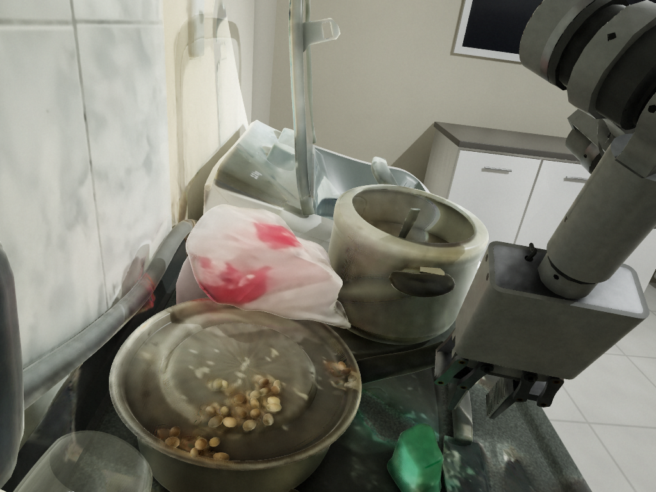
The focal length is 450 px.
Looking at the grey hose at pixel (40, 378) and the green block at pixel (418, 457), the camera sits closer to the grey hose.
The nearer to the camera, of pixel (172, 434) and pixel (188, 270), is pixel (172, 434).
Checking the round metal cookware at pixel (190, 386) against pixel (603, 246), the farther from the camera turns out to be the round metal cookware at pixel (190, 386).
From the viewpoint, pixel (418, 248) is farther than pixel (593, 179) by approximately two hundred sixty-seven millimetres.
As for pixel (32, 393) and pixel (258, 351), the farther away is pixel (258, 351).
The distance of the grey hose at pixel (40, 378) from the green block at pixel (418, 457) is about three hundred six millimetres.
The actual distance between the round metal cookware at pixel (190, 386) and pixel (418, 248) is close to two hundred seventy-five millimetres.
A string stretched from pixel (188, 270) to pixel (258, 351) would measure one hundred forty-one millimetres.
